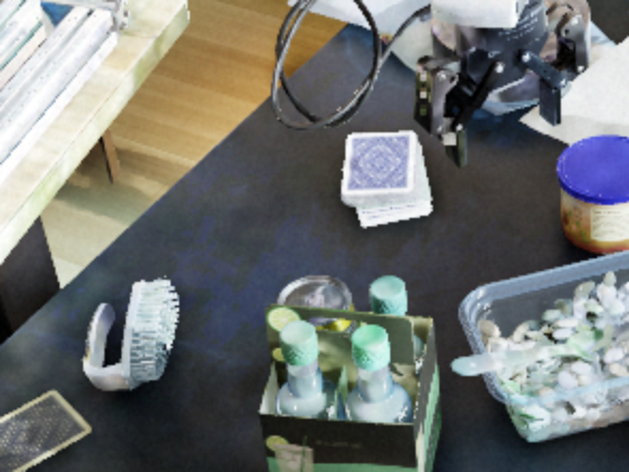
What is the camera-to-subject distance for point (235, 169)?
1.68 m

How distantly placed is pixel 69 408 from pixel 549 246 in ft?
1.41

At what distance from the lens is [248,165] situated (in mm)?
1681

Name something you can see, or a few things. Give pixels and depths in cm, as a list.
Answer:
- spoon (502, 362): 134.4 cm
- scrub brush (135, 359): 145.2 cm

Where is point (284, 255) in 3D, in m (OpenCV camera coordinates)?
(-0.026, 0.017, 1.577)

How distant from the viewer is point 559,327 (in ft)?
4.66

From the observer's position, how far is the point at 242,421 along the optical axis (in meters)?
1.43

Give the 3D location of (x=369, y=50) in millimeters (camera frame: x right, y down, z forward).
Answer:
(56, -184, 1804)

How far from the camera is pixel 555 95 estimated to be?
4.815ft

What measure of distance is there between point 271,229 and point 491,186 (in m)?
0.20

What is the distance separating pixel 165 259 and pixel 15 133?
0.18 meters

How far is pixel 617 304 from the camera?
1405 mm

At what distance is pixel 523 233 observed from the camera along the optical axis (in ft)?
5.13

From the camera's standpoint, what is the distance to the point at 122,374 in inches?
56.94
